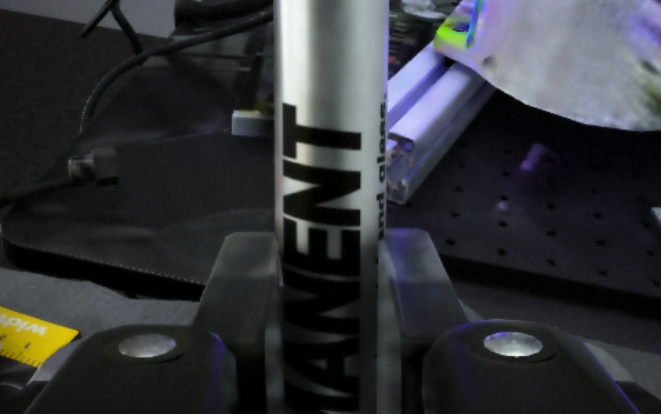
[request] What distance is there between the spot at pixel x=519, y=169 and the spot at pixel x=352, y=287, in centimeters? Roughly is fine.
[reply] 43 centimeters
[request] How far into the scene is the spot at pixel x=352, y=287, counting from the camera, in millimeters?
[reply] 95 millimeters
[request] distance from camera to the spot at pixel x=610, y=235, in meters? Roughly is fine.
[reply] 0.47 meters
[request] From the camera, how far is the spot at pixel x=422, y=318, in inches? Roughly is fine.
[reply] 3 inches
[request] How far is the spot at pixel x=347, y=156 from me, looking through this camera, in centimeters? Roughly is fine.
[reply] 9 centimeters
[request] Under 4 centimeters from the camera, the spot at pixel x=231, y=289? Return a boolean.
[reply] false
